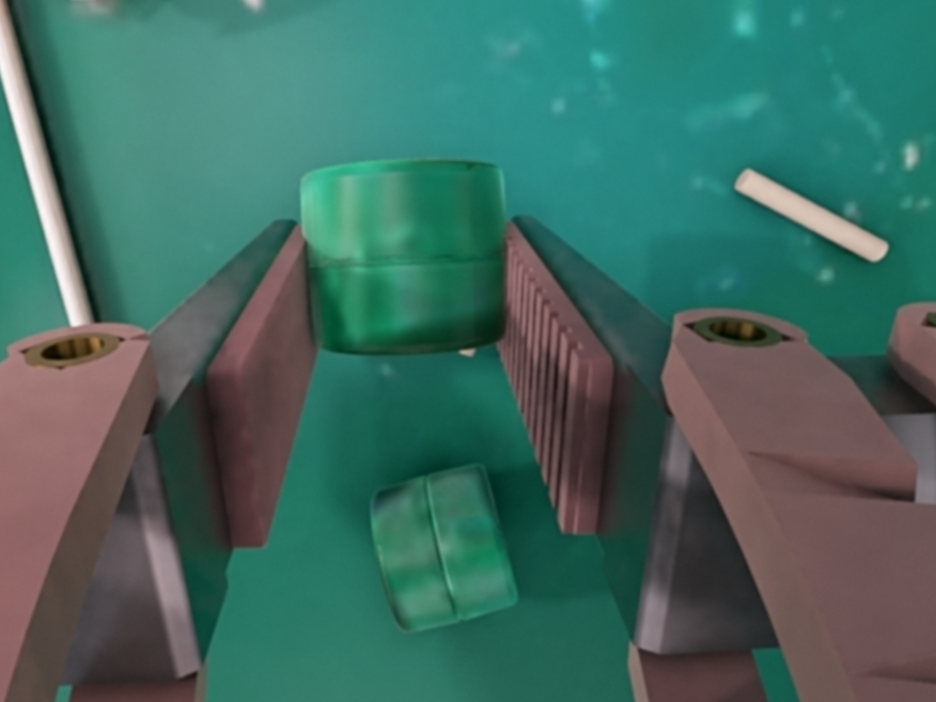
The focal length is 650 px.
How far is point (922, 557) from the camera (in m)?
0.026
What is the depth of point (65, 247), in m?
0.148
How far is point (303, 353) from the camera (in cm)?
9.1
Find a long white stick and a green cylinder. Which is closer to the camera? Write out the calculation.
Long white stick: pixel (20, 112), depth ≈ 14.3 cm
Green cylinder: pixel (440, 253), depth ≈ 9.0 cm
Compare the depths: 9.0 < 14.3
Closer to the camera: green cylinder
